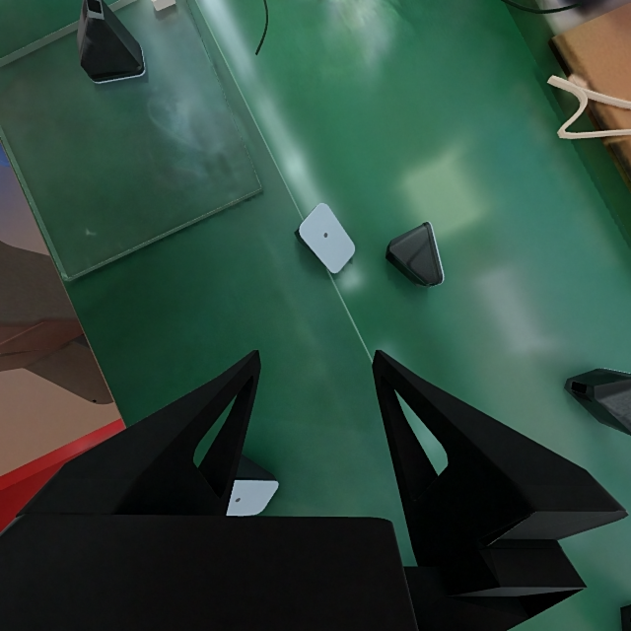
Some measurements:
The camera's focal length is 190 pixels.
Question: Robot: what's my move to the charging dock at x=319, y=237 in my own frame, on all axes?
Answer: Right: 4 mm, then up: 47 mm, then forward: 137 mm

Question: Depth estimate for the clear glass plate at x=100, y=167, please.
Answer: 238 mm

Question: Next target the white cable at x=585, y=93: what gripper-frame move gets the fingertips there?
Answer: Right: 316 mm, then up: 188 mm, then forward: 242 mm

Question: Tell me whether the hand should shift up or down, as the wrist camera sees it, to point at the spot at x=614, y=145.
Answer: Up

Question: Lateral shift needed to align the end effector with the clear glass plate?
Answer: Left: 273 mm

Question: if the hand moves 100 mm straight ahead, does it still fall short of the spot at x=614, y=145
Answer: Yes

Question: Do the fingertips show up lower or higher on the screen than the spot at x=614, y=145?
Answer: Lower

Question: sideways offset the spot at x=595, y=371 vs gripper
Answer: Right: 344 mm

